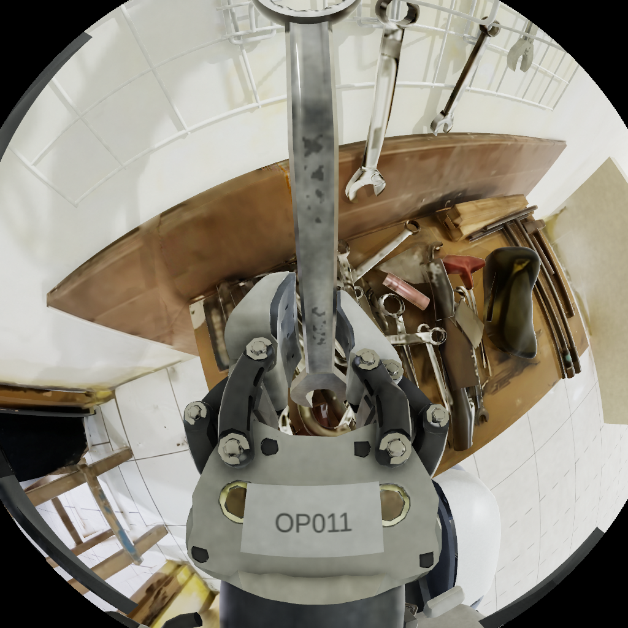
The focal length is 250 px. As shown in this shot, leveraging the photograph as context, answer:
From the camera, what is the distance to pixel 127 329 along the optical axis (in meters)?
0.337

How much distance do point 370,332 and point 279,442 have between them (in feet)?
0.187

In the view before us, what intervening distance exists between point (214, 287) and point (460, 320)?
1.137 ft

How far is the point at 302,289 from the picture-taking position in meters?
0.119

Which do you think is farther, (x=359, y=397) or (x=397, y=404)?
(x=359, y=397)

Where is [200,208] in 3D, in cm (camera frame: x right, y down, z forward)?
(-10.6, -9.8, 20.4)

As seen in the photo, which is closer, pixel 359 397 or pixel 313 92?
pixel 313 92

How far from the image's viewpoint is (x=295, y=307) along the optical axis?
0.115m

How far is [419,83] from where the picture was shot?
0.483 feet

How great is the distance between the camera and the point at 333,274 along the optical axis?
0.113 m

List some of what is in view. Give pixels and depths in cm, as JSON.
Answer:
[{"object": "long silver wrench", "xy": [367, 173], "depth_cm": 23.5}, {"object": "wooden stool", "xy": [78, 471], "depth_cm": 41.9}, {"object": "white wire grid rack", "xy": [67, 198], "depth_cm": 12.1}, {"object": "large silver combination wrench", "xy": [316, 129], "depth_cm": 7.0}]

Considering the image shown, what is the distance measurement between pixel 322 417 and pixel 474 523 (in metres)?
0.426

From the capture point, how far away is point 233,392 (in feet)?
0.221

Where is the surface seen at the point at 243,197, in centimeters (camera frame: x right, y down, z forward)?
(-6.7, -11.1, 21.7)

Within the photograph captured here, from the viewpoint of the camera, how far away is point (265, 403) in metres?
0.079

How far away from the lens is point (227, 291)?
1.034 ft

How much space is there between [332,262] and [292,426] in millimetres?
243

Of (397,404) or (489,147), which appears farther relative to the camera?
(489,147)
